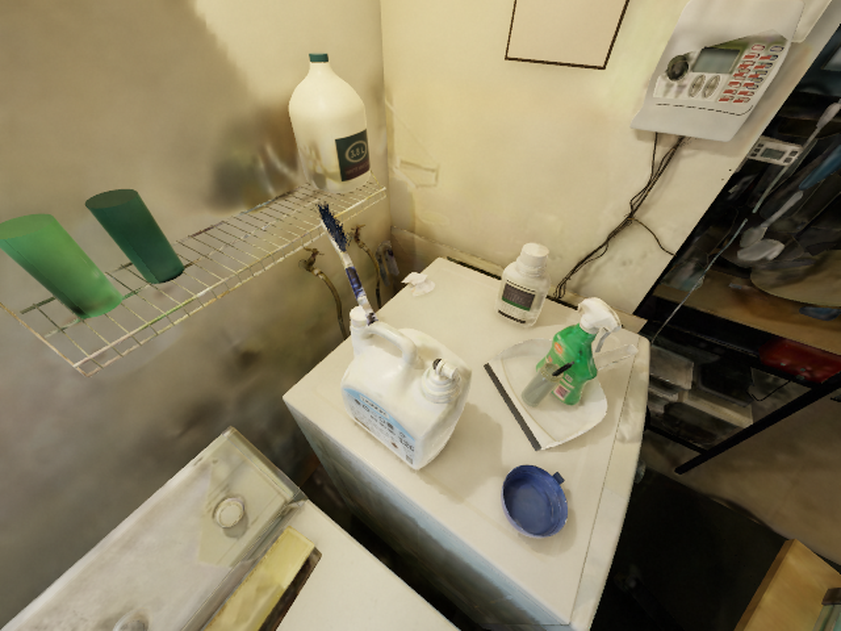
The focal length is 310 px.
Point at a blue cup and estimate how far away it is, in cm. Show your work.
Position in the image: (521, 492)
Edge pixels: (500, 500), (566, 500)
Size in the image = 566 - 500 = 66 px
True size ≈ 11.5 cm
Depth = focal length * true size / size in the image = 310 * 11.5 / 66 = 54.0 cm
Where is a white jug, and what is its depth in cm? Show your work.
Position in the image: (333, 122)
Edge pixels: (293, 131), (365, 113)
Size in the image = sqrt((365 - 293)^2 + (131 - 113)^2) = 74 px
True size ≈ 17.2 cm
Depth = focal length * true size / size in the image = 310 * 17.2 / 74 = 72.1 cm
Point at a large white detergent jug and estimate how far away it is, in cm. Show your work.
Position in the image: (393, 375)
Edge pixels: (353, 347), (454, 427)
Size in the image = sqrt((454 - 353)^2 + (427 - 347)^2) = 129 px
True size ≈ 22.7 cm
Depth = focal length * true size / size in the image = 310 * 22.7 / 129 = 54.6 cm
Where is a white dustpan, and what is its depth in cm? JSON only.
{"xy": [513, 371], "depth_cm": 76.1}
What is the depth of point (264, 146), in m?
0.717
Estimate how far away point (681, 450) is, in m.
1.649
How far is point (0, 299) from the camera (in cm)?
46.8
